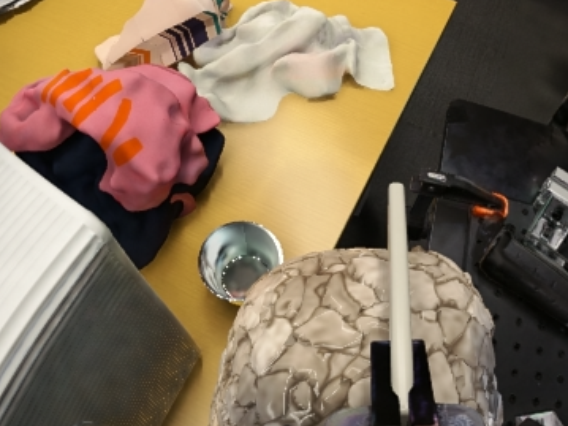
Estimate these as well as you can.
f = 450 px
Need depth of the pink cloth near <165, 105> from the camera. About 406 mm.
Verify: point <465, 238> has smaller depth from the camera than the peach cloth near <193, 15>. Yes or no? Yes
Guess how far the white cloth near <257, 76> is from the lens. 570 mm or so.
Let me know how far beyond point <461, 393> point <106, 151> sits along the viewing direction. Estimated 262 mm.
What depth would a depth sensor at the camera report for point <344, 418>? Somewhere near 106 mm.
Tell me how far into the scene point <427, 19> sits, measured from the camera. Around 655 mm.
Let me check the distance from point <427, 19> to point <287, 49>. It's about 267 mm.
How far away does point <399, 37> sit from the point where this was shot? Estimated at 633 mm.
